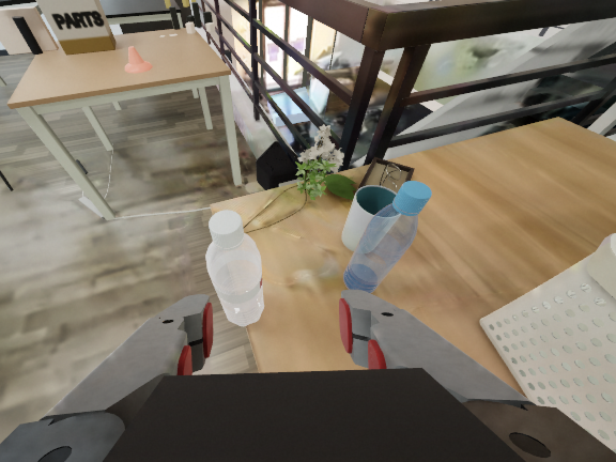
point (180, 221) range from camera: 137.8 centimetres
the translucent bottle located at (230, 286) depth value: 25.4 centimetres
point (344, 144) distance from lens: 95.7 centimetres
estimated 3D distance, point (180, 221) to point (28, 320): 84.1 centimetres
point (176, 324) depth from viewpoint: 11.2 centimetres
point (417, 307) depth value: 44.5 centimetres
